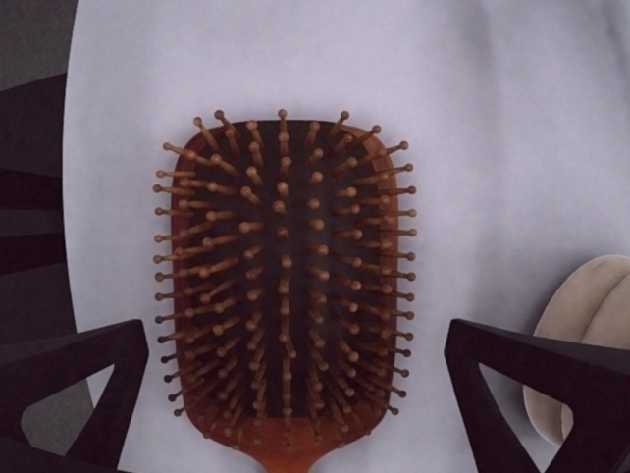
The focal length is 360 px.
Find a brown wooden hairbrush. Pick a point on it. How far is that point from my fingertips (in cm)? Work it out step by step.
Where the fingertips would meet: at (297, 342), depth ≈ 10.9 cm
Brown wooden hairbrush: at (314, 213), depth ≈ 11.5 cm
Forward = object depth − fingertip depth = 11.5 − 10.9 = 0.6 cm
Right of the fingertips ≈ 0.6 cm
Down from the fingertips ≈ -4.0 cm
Total distance = √(forward² + right² + down²) = √(0.6² + 0.6² + (-4.0)²) = 4.1 cm
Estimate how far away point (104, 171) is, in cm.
13.9
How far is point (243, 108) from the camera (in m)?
0.139
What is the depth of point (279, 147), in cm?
11.9
